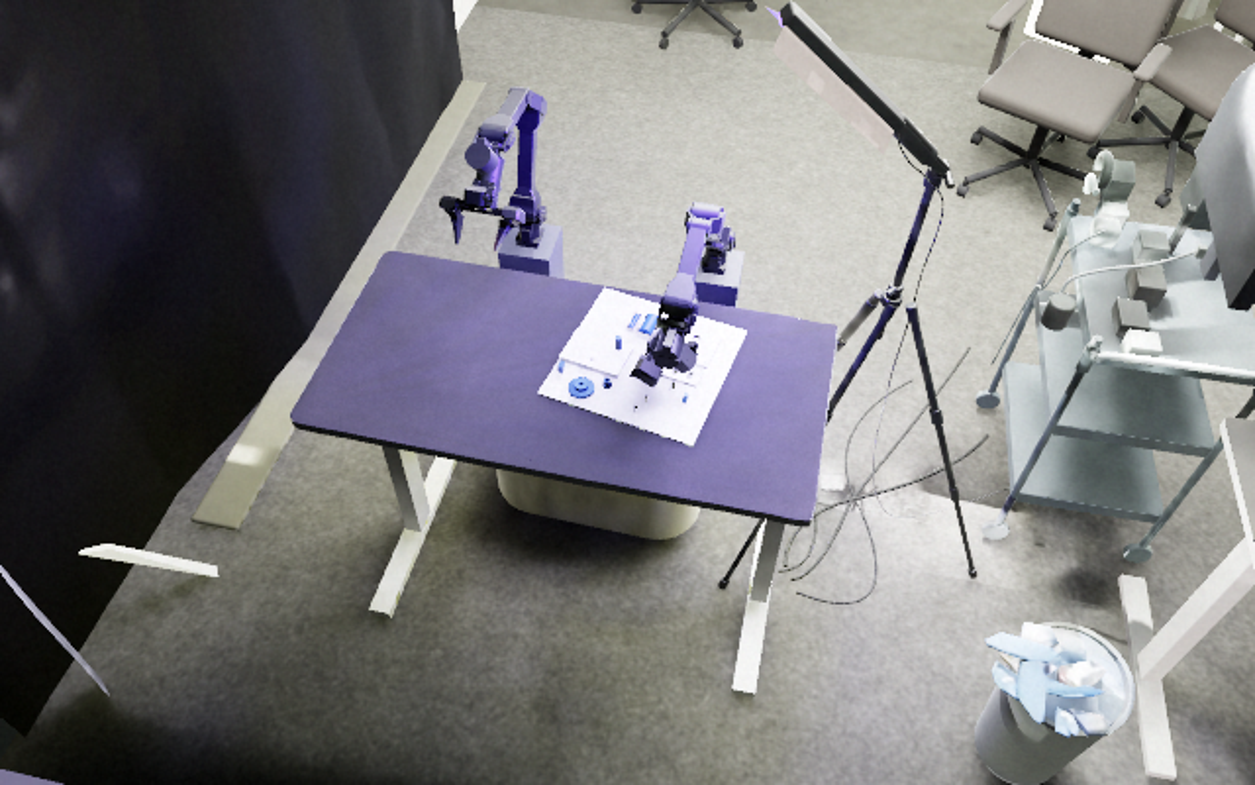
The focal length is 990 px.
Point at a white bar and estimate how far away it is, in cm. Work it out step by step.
Position in the image: (148, 560)
Edges: (88, 548), (217, 569)
Size in the image = √((217 - 88)² + (569 - 548)²) = 131 px
Physical size ≈ 37.9 cm
Distance from the camera = focal length × physical size / size in the image = 990 × 37.9 / 131 = 286.4 cm
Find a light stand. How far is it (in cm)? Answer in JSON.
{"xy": [857, 106], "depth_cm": 186.8}
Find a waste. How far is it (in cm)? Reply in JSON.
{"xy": [1036, 662], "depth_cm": 227.7}
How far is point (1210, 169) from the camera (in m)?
2.548
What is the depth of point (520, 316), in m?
2.458
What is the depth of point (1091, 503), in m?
2.864
